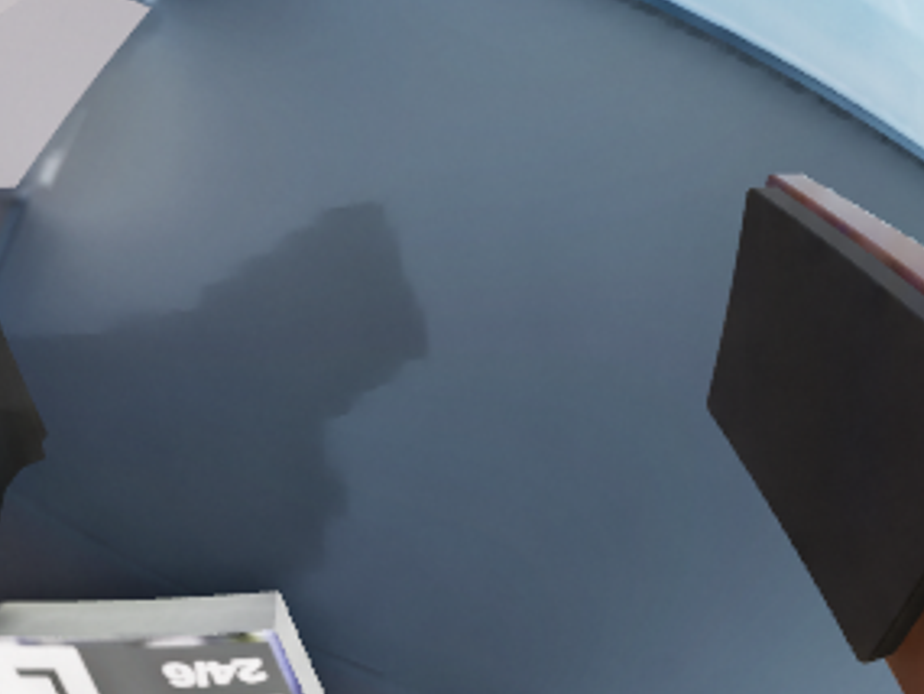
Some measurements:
What translation, sideways and vertical only, points the jaws at the small box at <196, 650> in meters? Positive means right and up. -0.028, -0.069
What translation, sideways and vertical only, points the jaws at the translucent strip at <69, 40> in meters? Count right and up as positive. -0.050, 0.021
How far ahead, along the approach direction, is the translucent strip at <69, 40> from the gripper fingers in meters? 0.063
How far should the end effector advance along its axis to be level with the small box at <196, 650> in meters? 0.011
